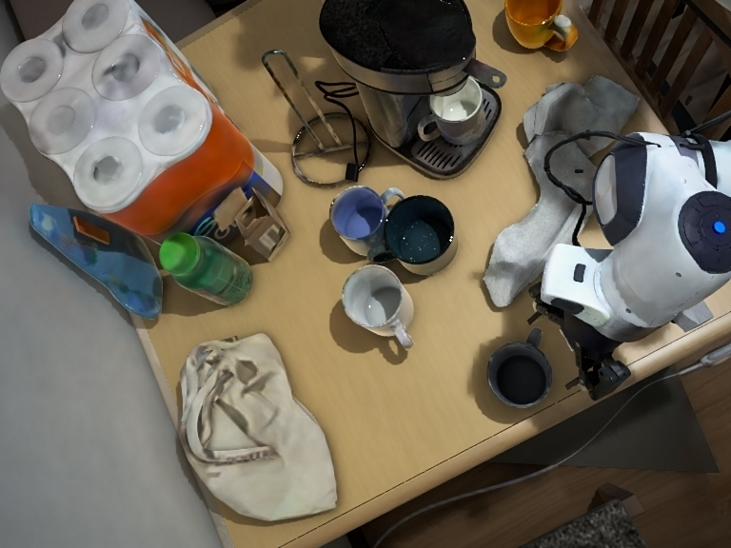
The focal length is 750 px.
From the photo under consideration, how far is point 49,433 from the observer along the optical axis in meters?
0.898

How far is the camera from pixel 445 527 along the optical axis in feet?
6.007

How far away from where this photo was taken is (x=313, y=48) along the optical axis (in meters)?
1.317

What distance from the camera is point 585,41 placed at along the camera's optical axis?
120.8 centimetres

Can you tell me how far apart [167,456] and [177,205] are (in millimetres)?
383

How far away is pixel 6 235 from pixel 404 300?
0.560 metres

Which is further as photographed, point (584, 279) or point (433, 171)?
point (433, 171)

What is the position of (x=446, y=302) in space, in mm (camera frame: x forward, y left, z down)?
(1165, -126, 43)

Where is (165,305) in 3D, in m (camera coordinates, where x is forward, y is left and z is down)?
(1.271, 0.338, 0.054)

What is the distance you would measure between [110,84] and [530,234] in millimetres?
640

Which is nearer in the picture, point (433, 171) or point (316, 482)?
point (316, 482)

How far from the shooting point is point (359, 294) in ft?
3.733

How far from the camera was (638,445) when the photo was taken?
5.801ft

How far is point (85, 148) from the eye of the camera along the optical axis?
1020 millimetres

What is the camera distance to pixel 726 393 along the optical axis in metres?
1.758

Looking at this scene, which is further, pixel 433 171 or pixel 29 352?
pixel 433 171

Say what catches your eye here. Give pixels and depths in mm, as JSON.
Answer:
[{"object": "coffee machine component", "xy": [477, 67], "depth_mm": 938}, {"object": "beige cloth bag", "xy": [266, 442], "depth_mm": 1089}, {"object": "green bottle", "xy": [214, 269], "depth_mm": 1107}, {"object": "drip tray", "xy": [442, 148], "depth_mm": 1200}, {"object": "tall light gray mug", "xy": [376, 300], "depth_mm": 1186}]

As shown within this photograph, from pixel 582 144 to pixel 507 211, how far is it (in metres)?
0.150
